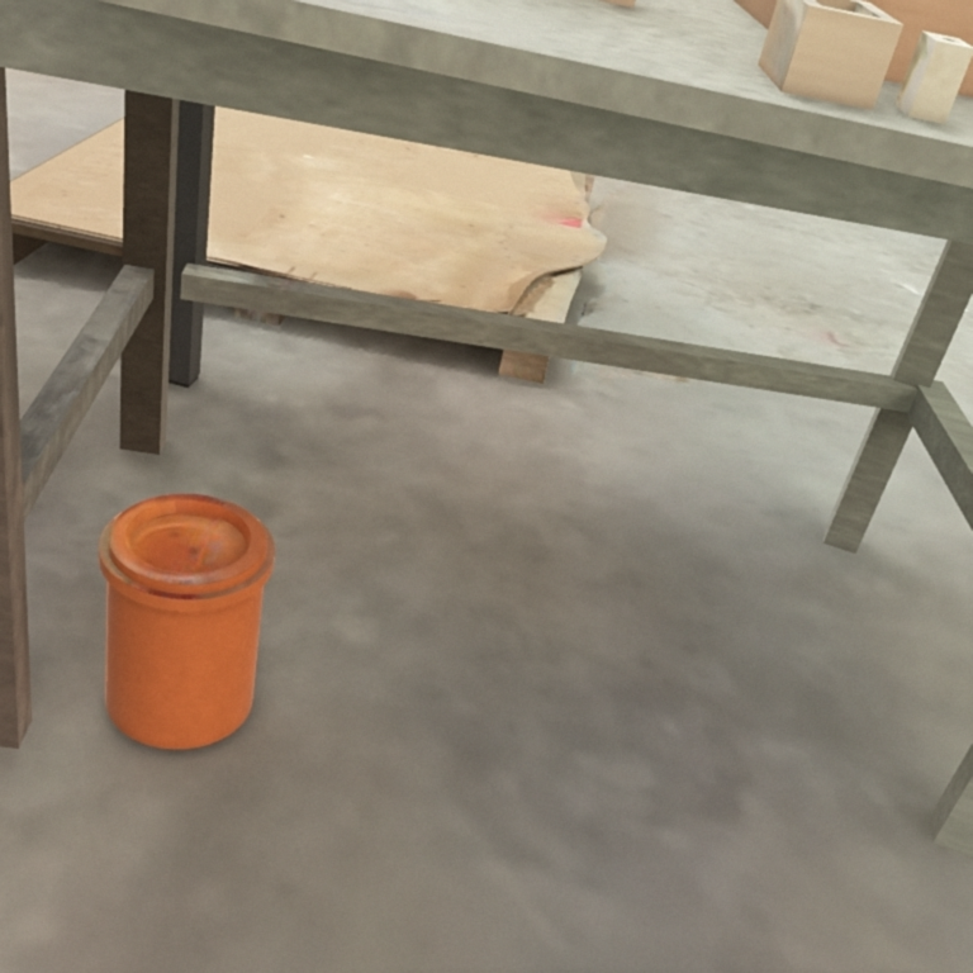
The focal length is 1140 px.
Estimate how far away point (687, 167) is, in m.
0.832
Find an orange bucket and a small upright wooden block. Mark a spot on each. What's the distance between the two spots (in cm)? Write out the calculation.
Orange bucket: pixel (202, 563), depth: about 108.6 cm
Small upright wooden block: pixel (949, 61), depth: about 65.2 cm
Difference across the image: about 62.4 cm
Depth difference = 108.6 - 65.2 = 43.4 cm
Total distance = sqrt(difference across the image^2 + depth difference^2) = sqrt(62.4^2 + 43.4^2) = 76.0 cm
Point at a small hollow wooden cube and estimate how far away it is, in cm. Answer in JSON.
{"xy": [848, 44], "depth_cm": 64.8}
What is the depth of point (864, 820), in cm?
125.6
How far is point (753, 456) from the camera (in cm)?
191.8
